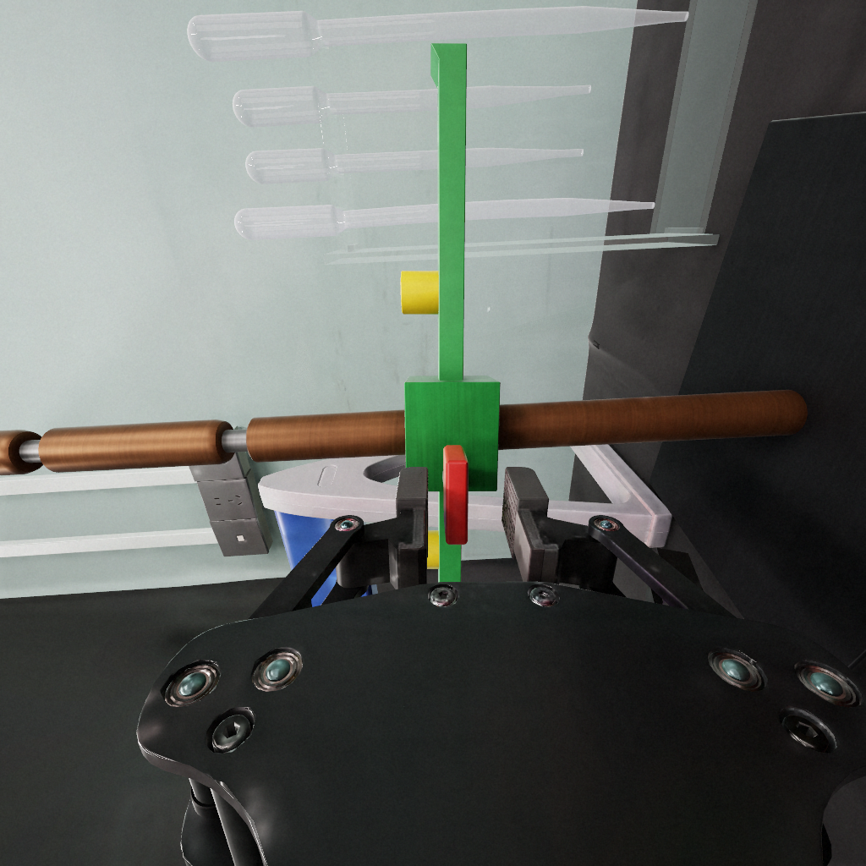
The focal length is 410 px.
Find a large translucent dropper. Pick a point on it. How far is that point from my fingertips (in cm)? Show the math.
Where the fingertips would meet: pixel (466, 498), depth ~ 11.8 cm
Large translucent dropper: pixel (232, 43), depth ~ 16.8 cm
Forward = object depth - fingertip depth = 16.8 - 11.8 = 5.0 cm
Right of the fingertips ~ -9.2 cm
Down from the fingertips ~ -17.8 cm
Straight-line distance = sqrt(forward**2 + right**2 + down**2) = sqrt(5.0**2 + (-9.2)**2 + (-17.8)**2) = 20.7 cm
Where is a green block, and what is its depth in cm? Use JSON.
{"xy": [449, 413], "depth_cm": 12.9}
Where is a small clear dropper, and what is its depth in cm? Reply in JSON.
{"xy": [291, 162], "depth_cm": 18.8}
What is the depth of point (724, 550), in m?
0.179
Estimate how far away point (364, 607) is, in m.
0.063
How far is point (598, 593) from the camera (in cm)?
6.6
